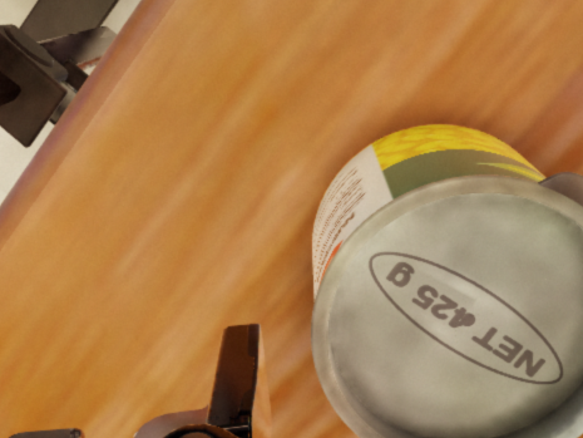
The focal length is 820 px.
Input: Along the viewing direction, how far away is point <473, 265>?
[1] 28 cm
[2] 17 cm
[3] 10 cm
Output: [2] 17 cm
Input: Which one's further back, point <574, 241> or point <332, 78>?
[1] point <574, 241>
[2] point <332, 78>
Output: [2] point <332, 78>
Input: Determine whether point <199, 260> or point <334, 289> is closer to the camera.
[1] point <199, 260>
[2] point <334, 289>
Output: [2] point <334, 289>
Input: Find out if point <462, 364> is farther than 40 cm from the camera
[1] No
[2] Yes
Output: [1] No
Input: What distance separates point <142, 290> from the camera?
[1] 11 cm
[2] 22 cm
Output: [2] 22 cm
